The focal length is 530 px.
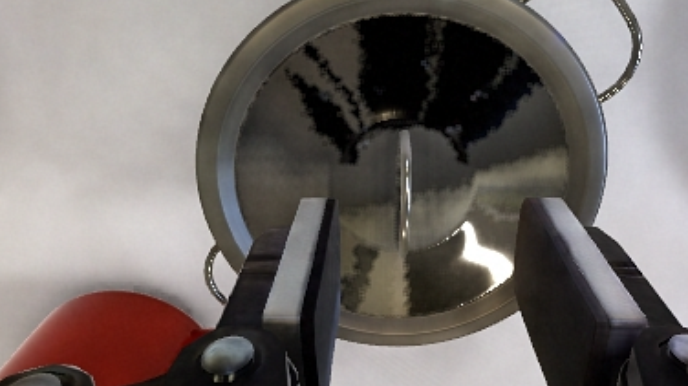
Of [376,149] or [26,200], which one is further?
[26,200]

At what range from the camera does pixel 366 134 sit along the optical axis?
0.125 metres

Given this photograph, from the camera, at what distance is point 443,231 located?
135 mm

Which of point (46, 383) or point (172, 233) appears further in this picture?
point (172, 233)

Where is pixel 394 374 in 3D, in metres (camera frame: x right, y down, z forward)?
(0.024, 0.084, 0.249)

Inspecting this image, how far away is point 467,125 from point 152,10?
4.73 inches

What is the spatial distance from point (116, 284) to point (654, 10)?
23.3 cm

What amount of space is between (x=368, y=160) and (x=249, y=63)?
0.035 meters

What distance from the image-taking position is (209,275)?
0.157m

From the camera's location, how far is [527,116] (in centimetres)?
12.3

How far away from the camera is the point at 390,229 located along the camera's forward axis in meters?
0.136

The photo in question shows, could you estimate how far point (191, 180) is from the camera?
0.211 metres

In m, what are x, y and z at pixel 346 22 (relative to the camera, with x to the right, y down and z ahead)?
(0.001, -0.037, 0.117)

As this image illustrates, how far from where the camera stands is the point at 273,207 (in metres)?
0.137

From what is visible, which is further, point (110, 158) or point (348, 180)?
point (110, 158)

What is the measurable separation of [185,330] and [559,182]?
0.164m

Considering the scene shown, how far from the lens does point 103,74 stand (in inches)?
7.67
